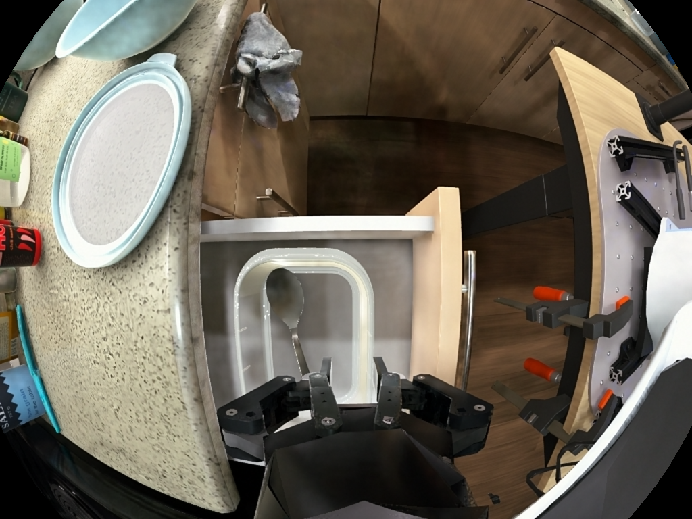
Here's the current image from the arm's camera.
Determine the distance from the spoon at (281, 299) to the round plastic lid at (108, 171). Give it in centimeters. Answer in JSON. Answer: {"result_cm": 21.9}
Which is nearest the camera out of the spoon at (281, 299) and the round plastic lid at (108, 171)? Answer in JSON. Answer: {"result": "round plastic lid"}
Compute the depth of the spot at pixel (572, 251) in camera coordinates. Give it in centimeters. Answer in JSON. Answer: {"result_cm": 100.8}
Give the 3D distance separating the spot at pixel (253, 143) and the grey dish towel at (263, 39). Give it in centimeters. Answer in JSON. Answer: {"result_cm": 17.2}
